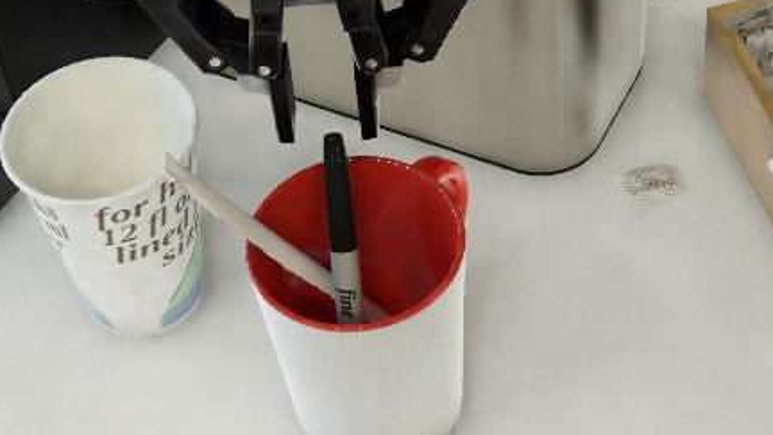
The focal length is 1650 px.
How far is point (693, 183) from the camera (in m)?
0.809
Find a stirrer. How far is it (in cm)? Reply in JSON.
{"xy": [262, 233], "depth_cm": 67.0}
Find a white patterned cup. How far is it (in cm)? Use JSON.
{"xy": [67, 167], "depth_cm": 77.8}
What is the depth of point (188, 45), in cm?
62.6
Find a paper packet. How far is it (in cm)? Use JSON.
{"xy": [664, 179], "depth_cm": 80.9}
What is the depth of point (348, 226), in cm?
69.2
